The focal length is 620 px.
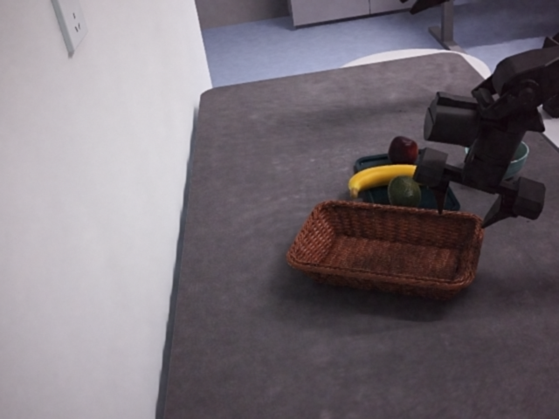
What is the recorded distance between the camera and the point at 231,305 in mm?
1041

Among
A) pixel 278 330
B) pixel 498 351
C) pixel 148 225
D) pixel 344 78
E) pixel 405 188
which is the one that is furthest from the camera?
pixel 344 78

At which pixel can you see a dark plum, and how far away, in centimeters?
[403, 152], 129.6 centimeters

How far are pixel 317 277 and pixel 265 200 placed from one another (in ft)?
1.067

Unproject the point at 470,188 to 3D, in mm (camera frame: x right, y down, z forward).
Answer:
(380, -41, 1239)

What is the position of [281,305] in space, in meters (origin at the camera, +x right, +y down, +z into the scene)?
(0.004, 0.157, 1.023)

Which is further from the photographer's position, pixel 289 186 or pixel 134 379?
pixel 289 186

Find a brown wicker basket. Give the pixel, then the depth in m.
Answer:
(383,235), 1.116 m

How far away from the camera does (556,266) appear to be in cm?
101.1

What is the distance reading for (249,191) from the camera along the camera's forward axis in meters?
1.349

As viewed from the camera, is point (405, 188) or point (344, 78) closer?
point (405, 188)

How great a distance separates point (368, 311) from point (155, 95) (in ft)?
2.080

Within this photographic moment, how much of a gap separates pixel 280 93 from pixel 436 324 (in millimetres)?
1023

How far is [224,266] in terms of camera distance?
1133 millimetres

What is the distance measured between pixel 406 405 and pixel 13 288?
53.0 centimetres

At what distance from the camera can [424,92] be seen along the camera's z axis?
5.472 ft

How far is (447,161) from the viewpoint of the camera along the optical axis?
52.90 inches

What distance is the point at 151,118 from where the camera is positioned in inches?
47.31

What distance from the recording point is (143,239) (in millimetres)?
993
